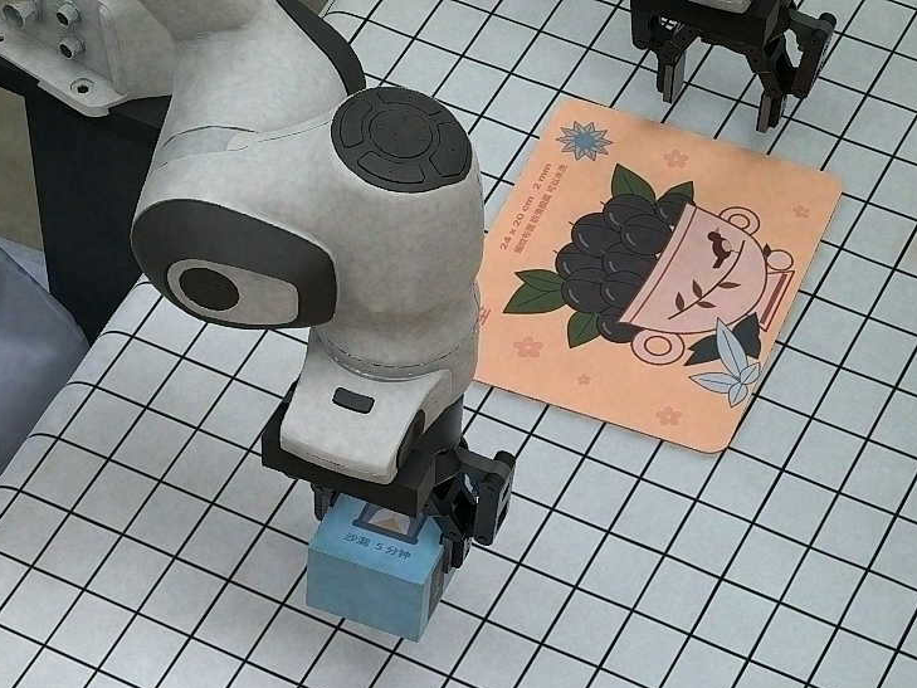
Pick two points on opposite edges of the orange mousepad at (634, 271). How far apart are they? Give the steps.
Physical size ~ 20.7 cm
Opposite edges: (491, 226), (785, 319)
Size in pixels = sqrt((785 - 491)**2 + (319 - 226)**2) = 308 px
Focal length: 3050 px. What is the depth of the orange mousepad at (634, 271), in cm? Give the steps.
Depth = focal length * physical size / size in pixels = 3050 * 20.7 / 308 = 205.0 cm
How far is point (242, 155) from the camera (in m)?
1.537
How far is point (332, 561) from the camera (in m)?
1.750
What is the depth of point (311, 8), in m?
3.253
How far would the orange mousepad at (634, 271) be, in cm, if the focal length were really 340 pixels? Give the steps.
Depth = focal length * physical size / size in pixels = 340 * 20.7 / 308 = 22.9 cm
